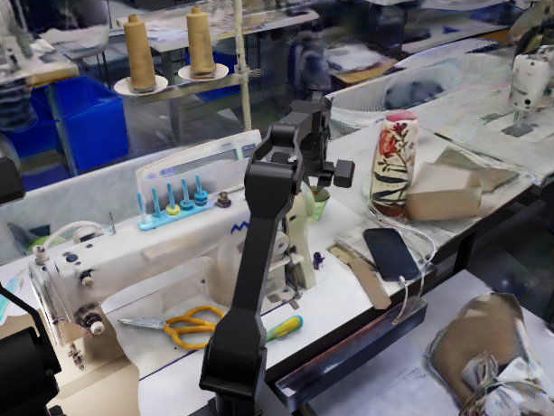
Q: Is point (111, 330) located more distant from the camera compared to point (403, 389)? Write 1 for yes and 0 for no.
A: 0
Q: i need the depth for the thread stand located at (144, 96)
Measure in cm.
A: That's 106.6 cm.
Q: Now determine: the beige block located at (433, 196) or the blue bobbin stand located at (149, 221), which is farther from the camera?
A: I think the beige block.
Q: Report the depth difference of point (485, 164) with respect to the brown strip located at (366, 283). Measure in cm.
A: Approximately 37.5 cm.
